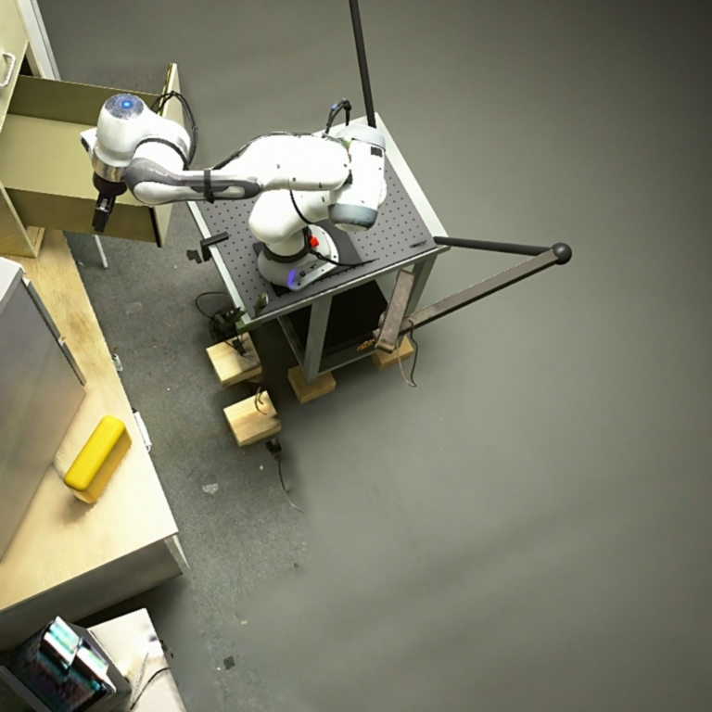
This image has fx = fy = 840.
Can you tell how far point (68, 232) is from the camera? Measure in m. Answer: 3.29
Can you tell how far point (62, 96) is from the camera? Measure in m. Answer: 2.18
Can you tell how far the dark box at (64, 680) is from the camera? Measure in m. Answer: 1.68
Can you tell how far point (261, 343) is from the camera? Measure in m. Answer: 3.21
Can you tell how far point (174, 268) is from the camera? Measure in m. Answer: 3.29
Can you tell how far point (463, 397) is from the camera? Measure in m. Answer: 3.22
